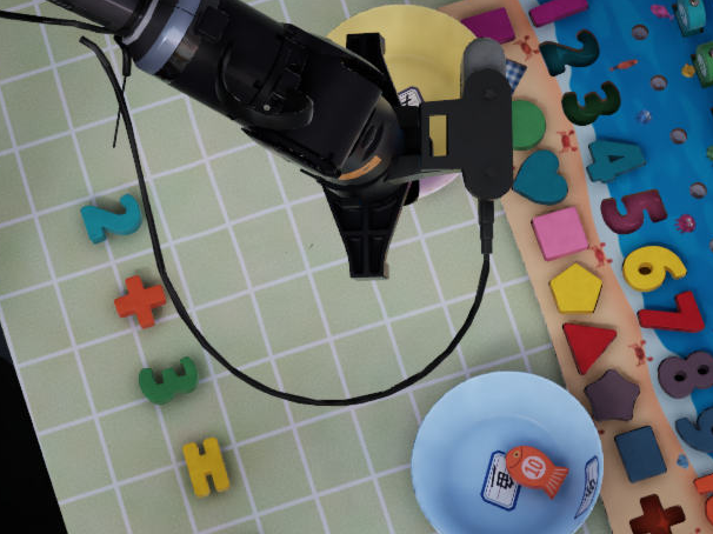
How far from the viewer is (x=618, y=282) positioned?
1.513 metres

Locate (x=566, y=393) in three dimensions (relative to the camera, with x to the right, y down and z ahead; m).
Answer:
(0.130, 0.078, 1.455)

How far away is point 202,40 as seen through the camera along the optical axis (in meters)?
1.193

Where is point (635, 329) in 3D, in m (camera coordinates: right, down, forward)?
(0.179, 0.040, 1.505)

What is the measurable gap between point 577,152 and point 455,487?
9.28 inches

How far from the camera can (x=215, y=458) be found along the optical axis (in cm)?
148.3

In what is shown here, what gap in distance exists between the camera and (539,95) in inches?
60.93

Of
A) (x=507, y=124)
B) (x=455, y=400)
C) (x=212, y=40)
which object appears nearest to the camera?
(x=212, y=40)

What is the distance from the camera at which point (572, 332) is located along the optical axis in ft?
4.918

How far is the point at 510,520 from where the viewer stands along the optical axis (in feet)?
4.850

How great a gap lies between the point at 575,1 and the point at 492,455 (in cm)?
31.0

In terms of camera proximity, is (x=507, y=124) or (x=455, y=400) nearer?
(x=507, y=124)

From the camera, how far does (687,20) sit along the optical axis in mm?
1539

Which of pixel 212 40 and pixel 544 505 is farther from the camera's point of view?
pixel 544 505

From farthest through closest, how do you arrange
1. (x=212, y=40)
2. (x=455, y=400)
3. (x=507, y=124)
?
(x=455, y=400) → (x=507, y=124) → (x=212, y=40)

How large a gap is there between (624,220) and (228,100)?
0.443 m

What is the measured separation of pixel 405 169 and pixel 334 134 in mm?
120

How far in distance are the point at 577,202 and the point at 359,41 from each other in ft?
0.721

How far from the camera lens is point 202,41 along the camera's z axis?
3.913 feet

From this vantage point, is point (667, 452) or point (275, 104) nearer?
point (275, 104)

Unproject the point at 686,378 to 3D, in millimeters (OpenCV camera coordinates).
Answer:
(209, 71, 1490)

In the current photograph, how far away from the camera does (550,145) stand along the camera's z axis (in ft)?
5.048

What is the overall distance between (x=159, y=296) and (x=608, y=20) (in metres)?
0.351
